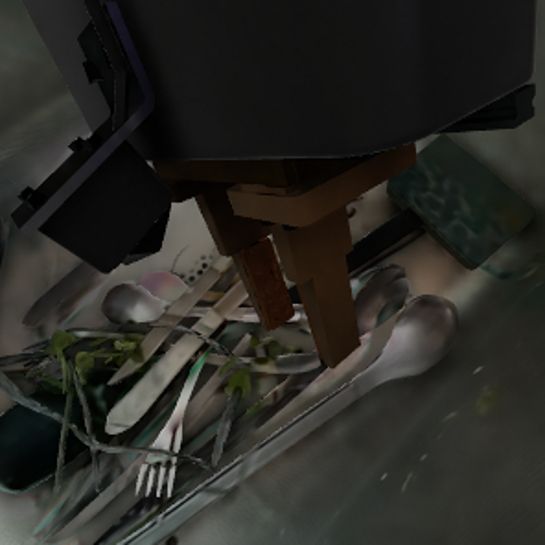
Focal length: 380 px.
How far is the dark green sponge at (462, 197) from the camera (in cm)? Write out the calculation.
Physical size: about 7.1 cm
Opposite edges: (428, 233), (489, 169)
Apparent size = sqrt((489 - 428)^2 + (233 - 169)^2) = 88 px
Distance = focal length * physical size / apparent size = 380 * 7.1 / 88 = 30.7 cm
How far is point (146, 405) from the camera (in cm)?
26.2
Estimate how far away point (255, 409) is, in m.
0.265
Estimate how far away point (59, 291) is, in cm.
30.6
